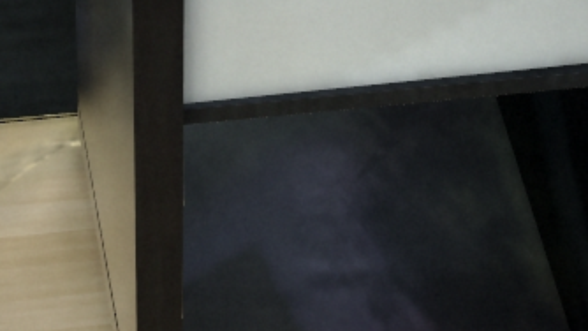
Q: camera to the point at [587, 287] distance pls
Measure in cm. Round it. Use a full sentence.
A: From the viewpoint of this photo, the point at [587, 287] is 241 cm away.
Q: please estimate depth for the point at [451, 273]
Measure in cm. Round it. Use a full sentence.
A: In camera coordinates, the point at [451, 273] has a depth of 253 cm.
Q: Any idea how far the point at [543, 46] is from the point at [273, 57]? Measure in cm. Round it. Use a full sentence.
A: In the real scene, the point at [543, 46] and the point at [273, 57] are separated by 20 cm, point to point.
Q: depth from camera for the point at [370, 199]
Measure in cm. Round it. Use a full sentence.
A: From where the picture was taken, the point at [370, 199] is about 259 cm away.
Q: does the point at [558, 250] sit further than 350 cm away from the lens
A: no
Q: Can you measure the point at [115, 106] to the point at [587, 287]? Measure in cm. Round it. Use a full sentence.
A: The straight-line distance between the point at [115, 106] and the point at [587, 287] is 42 cm.
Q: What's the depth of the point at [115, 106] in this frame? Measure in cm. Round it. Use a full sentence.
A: The point at [115, 106] lies at roughly 228 cm from the camera.
